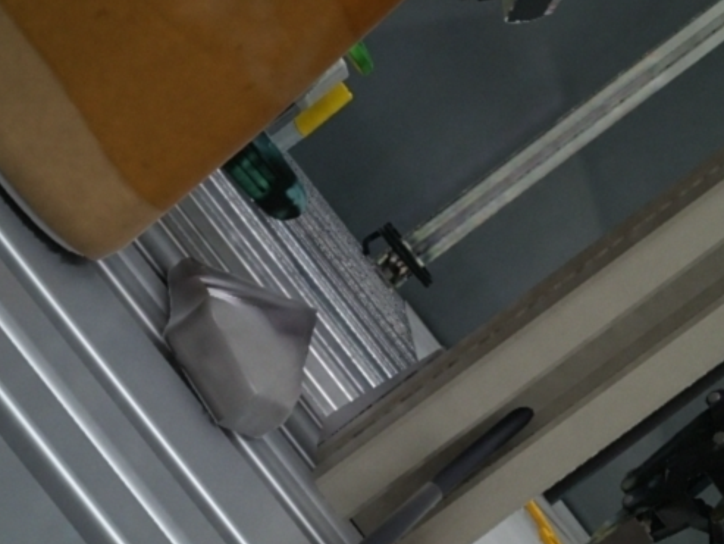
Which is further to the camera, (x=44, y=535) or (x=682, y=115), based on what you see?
(x=682, y=115)

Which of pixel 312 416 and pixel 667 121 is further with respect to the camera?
pixel 667 121

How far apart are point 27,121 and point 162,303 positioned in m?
0.061

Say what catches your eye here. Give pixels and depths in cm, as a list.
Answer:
- yellow bubble ring (547, 540): 61.7 cm

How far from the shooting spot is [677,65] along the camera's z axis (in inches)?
41.81

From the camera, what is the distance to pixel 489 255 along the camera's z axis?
1175 mm

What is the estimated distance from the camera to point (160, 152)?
182 mm

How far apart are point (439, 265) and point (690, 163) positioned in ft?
0.819

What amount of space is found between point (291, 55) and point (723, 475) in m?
0.489

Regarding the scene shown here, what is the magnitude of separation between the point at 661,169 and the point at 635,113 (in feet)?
0.187

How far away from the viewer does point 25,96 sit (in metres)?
0.179

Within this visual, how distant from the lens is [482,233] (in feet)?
3.850

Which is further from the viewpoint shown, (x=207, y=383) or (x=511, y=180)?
(x=511, y=180)

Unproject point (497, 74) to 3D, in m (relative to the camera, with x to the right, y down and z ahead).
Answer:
(0.124, -0.182, 1.163)

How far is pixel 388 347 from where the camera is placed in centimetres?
62.6

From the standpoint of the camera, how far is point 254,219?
480 mm

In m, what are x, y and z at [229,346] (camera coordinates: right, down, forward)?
(-0.021, 0.012, 0.205)

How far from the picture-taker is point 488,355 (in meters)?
0.238
